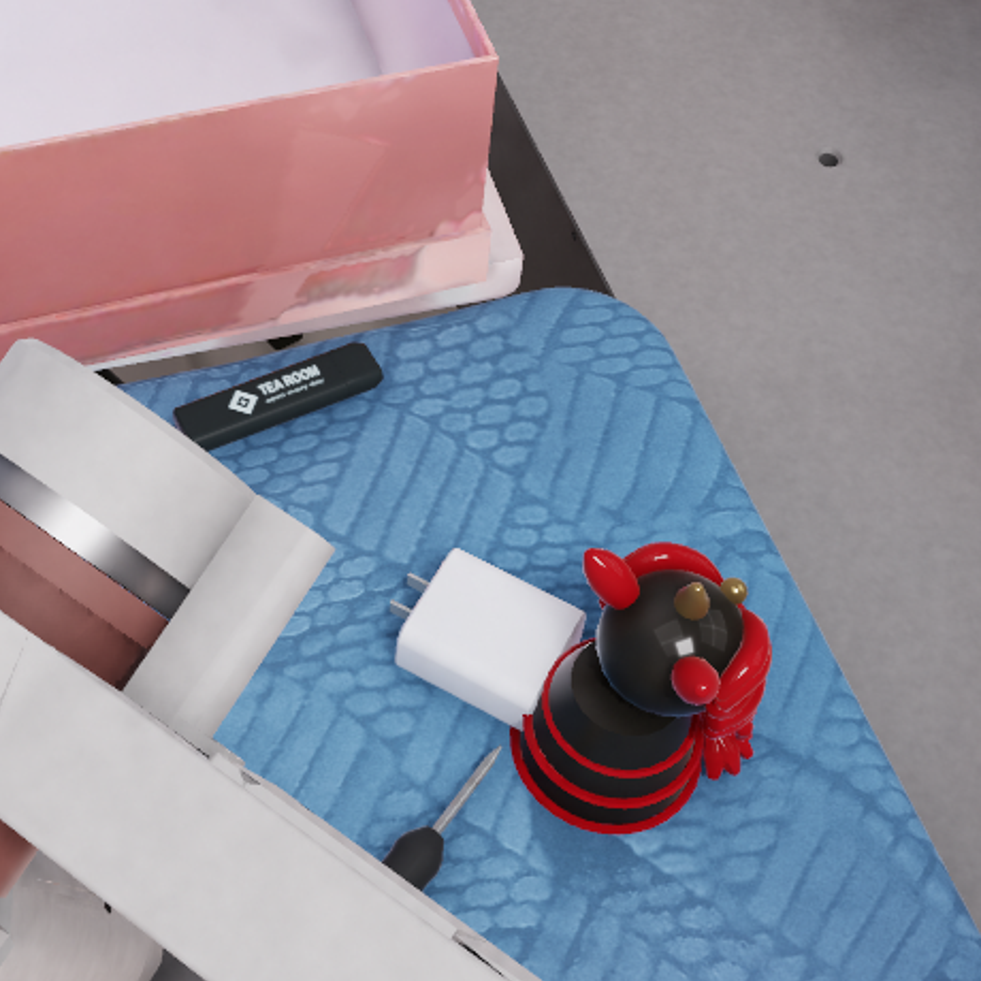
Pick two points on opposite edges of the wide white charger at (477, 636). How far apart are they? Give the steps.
Real span ≈ 4.5 cm
Edge pixels: (448, 692), (509, 576)
Span in pixels = sqrt((509 - 448)^2 + (692 - 576)^2) = 131 px
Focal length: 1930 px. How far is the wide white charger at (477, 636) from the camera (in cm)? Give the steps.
Distance from the camera = focal length * real span / span in pixels = 1930 * 4.5 / 131 = 66.3 cm
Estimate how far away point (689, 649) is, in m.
0.591
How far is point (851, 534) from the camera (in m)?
0.766
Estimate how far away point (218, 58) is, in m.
0.853
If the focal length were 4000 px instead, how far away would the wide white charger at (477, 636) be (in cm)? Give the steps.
Distance from the camera = focal length * real span / span in pixels = 4000 * 4.5 / 131 = 137.4 cm
